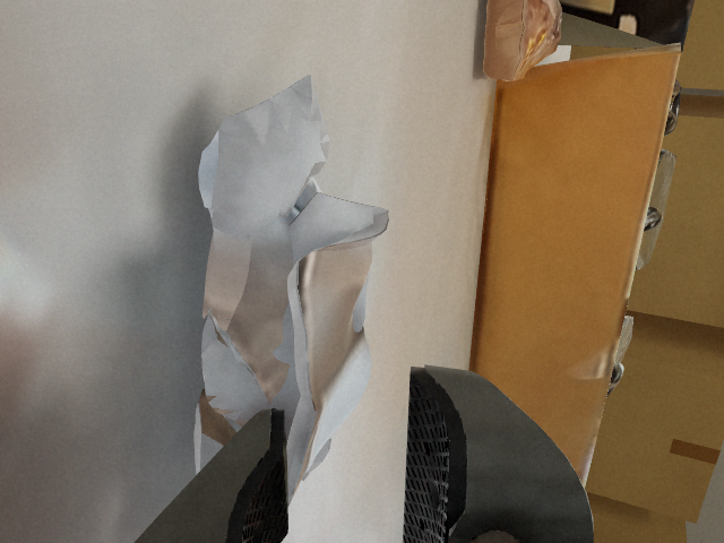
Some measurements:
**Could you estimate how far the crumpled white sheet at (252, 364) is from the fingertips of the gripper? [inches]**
1.0

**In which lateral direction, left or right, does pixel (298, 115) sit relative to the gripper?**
left

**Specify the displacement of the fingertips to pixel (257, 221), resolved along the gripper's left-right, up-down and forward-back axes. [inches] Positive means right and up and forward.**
-0.7, 1.6, 0.6

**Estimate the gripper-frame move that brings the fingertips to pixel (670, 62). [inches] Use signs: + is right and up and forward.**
7.7, 1.3, 11.4

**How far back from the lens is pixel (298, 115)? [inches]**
4.8

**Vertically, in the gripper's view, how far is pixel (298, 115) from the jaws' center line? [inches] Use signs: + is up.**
2.4

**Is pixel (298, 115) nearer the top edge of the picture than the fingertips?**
yes

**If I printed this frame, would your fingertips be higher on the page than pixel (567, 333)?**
no

